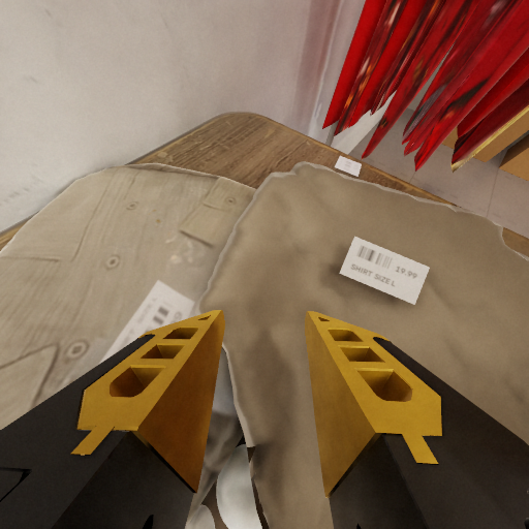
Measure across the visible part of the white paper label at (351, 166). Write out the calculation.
Actual size ≈ 3.8 cm
Edge pixels: (337, 161), (359, 170)
Size in the image = √((359 - 337)² + (170 - 161)²) = 24 px
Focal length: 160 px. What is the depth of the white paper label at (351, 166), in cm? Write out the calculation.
Distance = focal length · actual size / size in the image = 160 · 3.8 / 24 = 25.3 cm
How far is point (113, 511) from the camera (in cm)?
2.7
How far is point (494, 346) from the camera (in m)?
0.131
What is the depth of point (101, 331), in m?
0.124
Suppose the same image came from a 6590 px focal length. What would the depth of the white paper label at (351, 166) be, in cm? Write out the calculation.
Distance = focal length · actual size / size in the image = 6590 · 3.8 / 24 = 1043.4 cm
